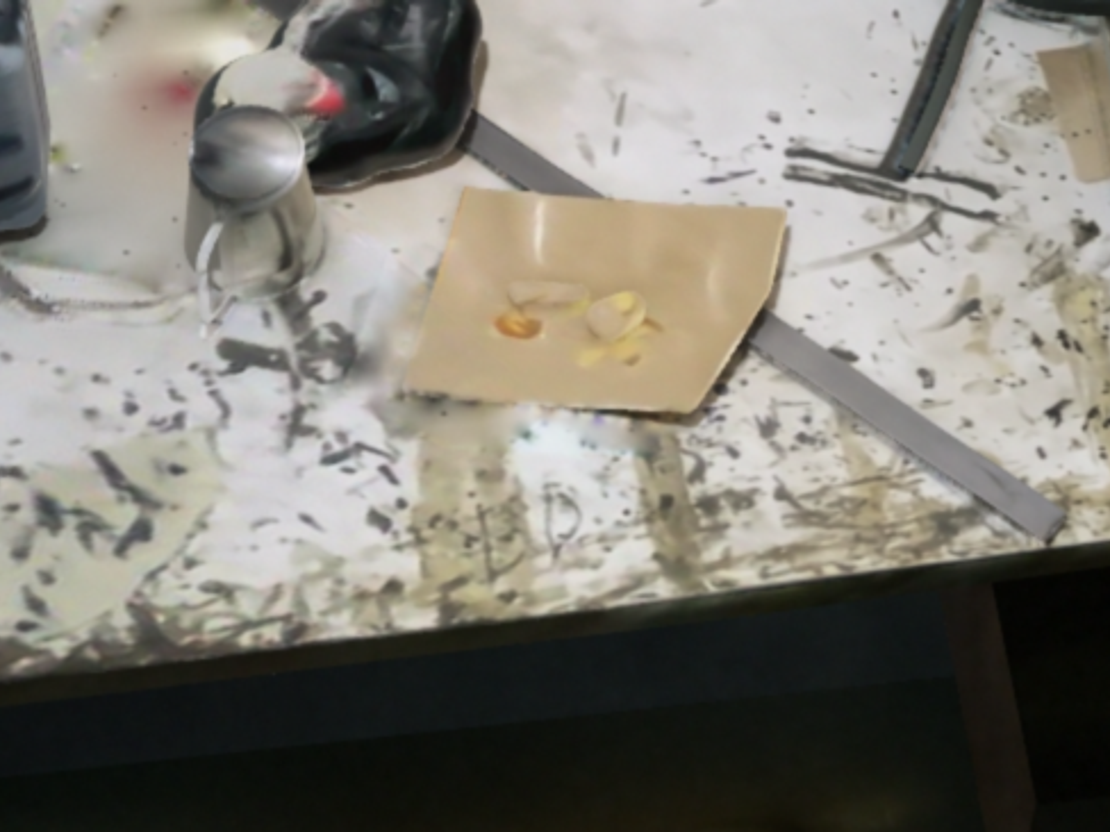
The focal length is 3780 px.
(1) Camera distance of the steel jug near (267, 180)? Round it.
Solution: 9 feet
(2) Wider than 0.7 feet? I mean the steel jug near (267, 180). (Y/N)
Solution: N
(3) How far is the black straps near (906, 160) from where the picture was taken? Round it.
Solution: 9 feet
